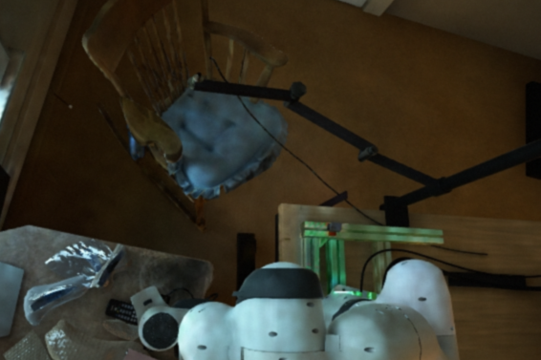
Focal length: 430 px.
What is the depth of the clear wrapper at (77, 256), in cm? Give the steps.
Actual span ≈ 11.2 cm
Edge pixels: (65, 247), (98, 271)
Apparent span = √((98 − 65)² + (271 − 247)²) = 41 px
Distance from the camera = focal length × actual span / apparent span = 430 × 11.2 / 41 = 117.5 cm
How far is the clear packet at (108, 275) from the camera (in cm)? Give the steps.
Actual span ≈ 12.3 cm
Edge pixels: (99, 289), (127, 250)
Apparent span = √((127 − 99)² + (289 − 250)²) = 48 px
Distance from the camera = focal length × actual span / apparent span = 430 × 12.3 / 48 = 110.2 cm
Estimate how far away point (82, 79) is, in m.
1.88
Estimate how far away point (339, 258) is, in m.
1.13
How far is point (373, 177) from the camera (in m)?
2.06
